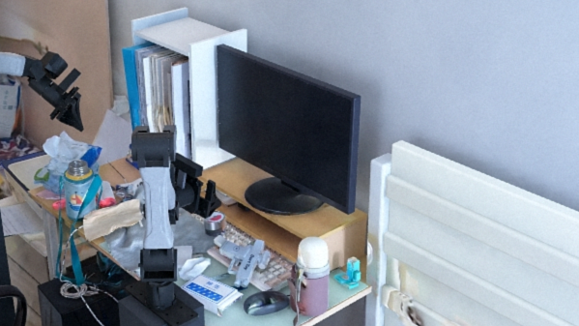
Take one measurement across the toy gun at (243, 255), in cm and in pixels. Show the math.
Real size ≈ 9.4 cm
Edge pixels: (231, 261), (264, 246)
Apparent size = √((264 - 231)² + (261 - 246)²) = 36 px
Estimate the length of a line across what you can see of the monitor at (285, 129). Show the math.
Real size ≈ 37.4 cm
Edge pixels: (281, 214), (289, 68)
Apparent size = √((289 - 281)² + (214 - 68)²) = 146 px
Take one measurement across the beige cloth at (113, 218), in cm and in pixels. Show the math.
Real size ≈ 16.5 cm
Edge pixels: (83, 227), (140, 211)
Apparent size = √((140 - 83)² + (227 - 211)²) = 59 px
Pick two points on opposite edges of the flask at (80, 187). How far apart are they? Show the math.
Real size ≈ 17.3 cm
Edge pixels: (80, 159), (80, 221)
Apparent size = 221 - 159 = 62 px
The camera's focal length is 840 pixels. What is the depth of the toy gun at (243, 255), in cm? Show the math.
Distance from the camera = focal length × real size / apparent size = 840 × 9.4 / 36 = 219.3 cm
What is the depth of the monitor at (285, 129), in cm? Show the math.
Distance from the camera = focal length × real size / apparent size = 840 × 37.4 / 146 = 215.2 cm
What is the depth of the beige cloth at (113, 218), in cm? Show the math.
Distance from the camera = focal length × real size / apparent size = 840 × 16.5 / 59 = 234.9 cm
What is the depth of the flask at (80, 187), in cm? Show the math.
Distance from the camera = focal length × real size / apparent size = 840 × 17.3 / 62 = 234.4 cm
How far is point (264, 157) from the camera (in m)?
2.195
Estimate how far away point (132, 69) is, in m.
2.385
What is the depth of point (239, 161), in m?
2.404
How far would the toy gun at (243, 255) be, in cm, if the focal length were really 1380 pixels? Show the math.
Distance from the camera = focal length × real size / apparent size = 1380 × 9.4 / 36 = 360.3 cm
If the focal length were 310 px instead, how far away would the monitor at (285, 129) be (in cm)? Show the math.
Distance from the camera = focal length × real size / apparent size = 310 × 37.4 / 146 = 79.4 cm
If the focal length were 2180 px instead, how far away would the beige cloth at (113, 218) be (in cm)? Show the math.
Distance from the camera = focal length × real size / apparent size = 2180 × 16.5 / 59 = 609.7 cm
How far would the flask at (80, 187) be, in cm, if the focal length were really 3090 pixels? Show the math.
Distance from the camera = focal length × real size / apparent size = 3090 × 17.3 / 62 = 862.2 cm
